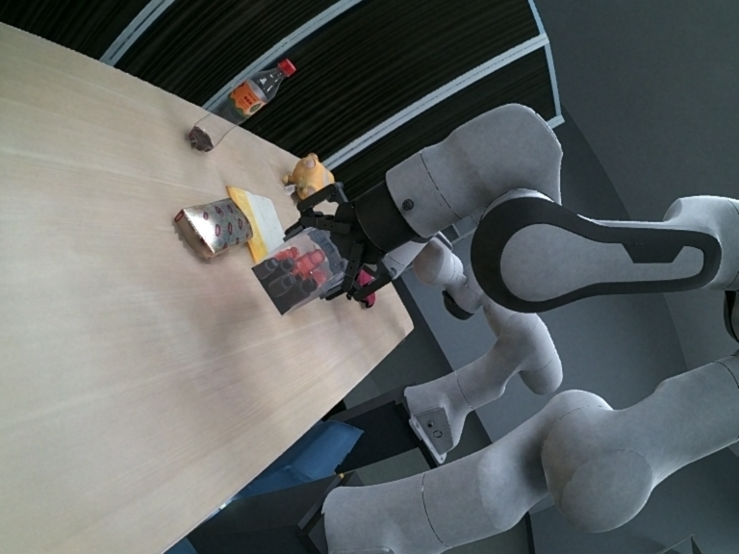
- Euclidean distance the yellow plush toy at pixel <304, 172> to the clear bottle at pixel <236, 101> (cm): 36.5
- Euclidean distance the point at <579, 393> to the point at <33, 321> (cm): 60.0
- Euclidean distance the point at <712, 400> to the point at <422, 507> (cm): 35.3
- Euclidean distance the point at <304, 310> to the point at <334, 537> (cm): 42.3
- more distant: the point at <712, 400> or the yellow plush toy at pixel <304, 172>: yellow plush toy at pixel <304, 172>
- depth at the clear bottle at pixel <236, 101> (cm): 56.8
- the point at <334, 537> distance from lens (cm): 37.4
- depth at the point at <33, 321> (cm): 22.2
